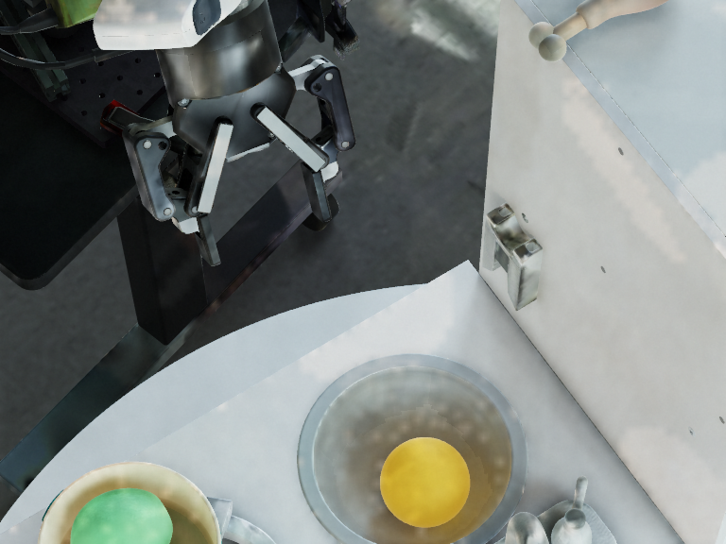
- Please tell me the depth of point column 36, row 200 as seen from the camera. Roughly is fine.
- 2.3 metres
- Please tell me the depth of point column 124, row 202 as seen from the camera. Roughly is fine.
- 2.3 metres
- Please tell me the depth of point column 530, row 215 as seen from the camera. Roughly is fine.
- 1.6 metres
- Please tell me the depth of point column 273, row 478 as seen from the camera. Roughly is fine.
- 1.7 metres
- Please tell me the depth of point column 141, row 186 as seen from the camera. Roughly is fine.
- 1.5 metres
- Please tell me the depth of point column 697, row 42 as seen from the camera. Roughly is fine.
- 1.4 metres
